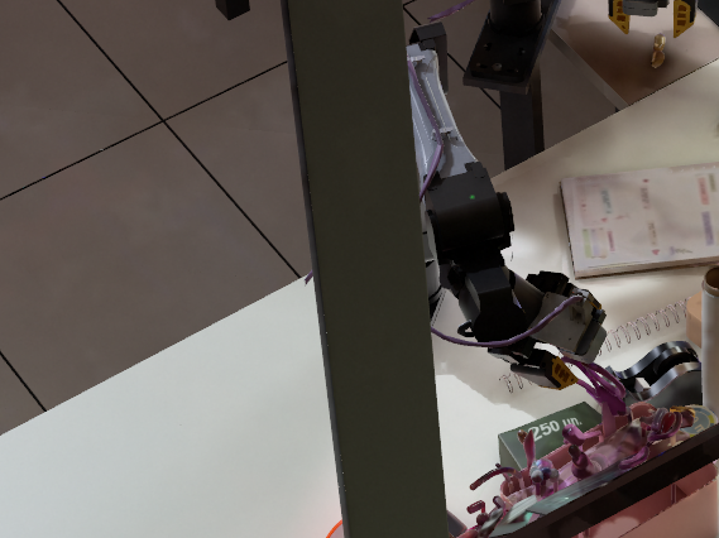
Input: Which of these is closer to the viewer: point (x=75, y=292) or the purple scissors at (x=608, y=414)? Reply in plain English.
Output: The purple scissors at (x=608, y=414), I think.
Input: does point (x=377, y=44) sit further than 5 metres away from the lens
Write 1 for yes and 0 for no.
Output: 0
Input: camera distance: the whitish hollow tube at (x=714, y=387) less than point (x=380, y=59)? Write 1 for yes and 0 for no.
Output: 0
Input: What's the range from the camera to point (x=332, y=143)? Reply in plain English.
Output: 3.34 metres, roughly.
